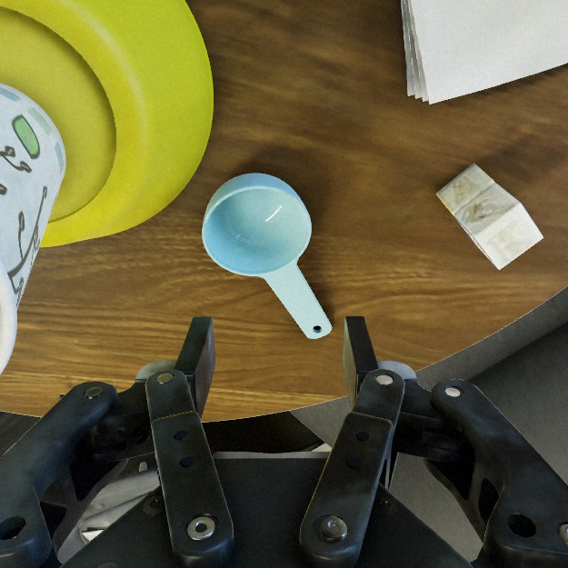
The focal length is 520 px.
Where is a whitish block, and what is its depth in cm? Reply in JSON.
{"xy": [497, 238], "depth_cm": 28.1}
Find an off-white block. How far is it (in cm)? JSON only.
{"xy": [471, 175], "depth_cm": 31.4}
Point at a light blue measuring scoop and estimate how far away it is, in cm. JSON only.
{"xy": [254, 219], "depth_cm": 31.9}
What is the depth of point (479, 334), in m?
0.40
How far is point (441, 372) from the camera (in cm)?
133.1
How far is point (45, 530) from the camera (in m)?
0.11
